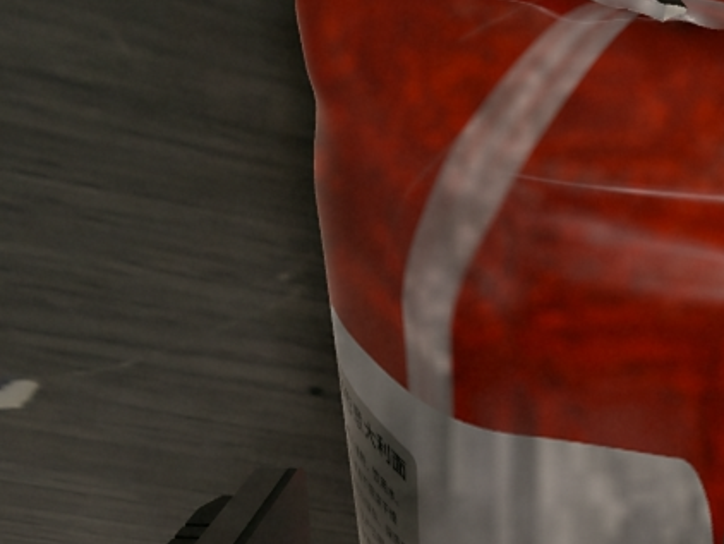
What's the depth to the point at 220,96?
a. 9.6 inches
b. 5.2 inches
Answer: b
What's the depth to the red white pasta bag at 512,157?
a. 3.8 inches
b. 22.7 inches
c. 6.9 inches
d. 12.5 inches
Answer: a
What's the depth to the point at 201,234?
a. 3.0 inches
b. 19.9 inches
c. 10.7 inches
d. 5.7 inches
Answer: d
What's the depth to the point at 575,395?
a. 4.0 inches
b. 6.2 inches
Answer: a
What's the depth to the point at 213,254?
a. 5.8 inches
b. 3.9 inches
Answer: a
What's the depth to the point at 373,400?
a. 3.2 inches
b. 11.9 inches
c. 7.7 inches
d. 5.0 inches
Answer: d
